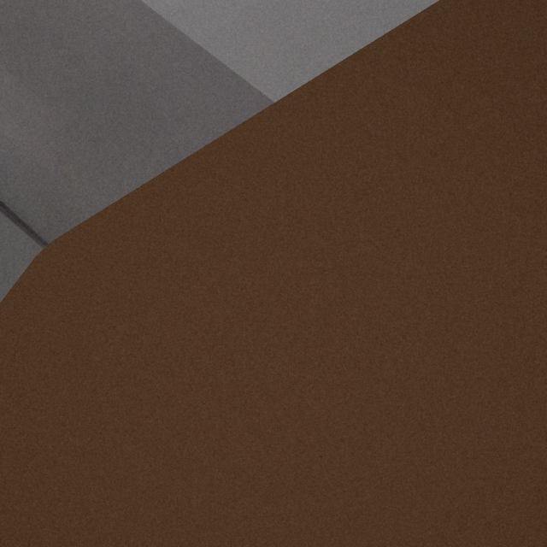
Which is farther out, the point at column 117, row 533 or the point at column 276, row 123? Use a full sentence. For the point at column 117, row 533 versus the point at column 276, row 123, the deeper object is the point at column 276, row 123.
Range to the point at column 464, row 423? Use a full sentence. The distance from the camera to the point at column 464, row 423 comes out to 0.366 meters.
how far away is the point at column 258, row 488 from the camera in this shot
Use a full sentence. The distance from the camera to the point at column 258, row 488 comes out to 0.339 meters.
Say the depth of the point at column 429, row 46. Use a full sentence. The estimated depth of the point at column 429, row 46 from the camera is 0.475 meters.
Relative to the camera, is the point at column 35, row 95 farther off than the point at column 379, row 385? yep
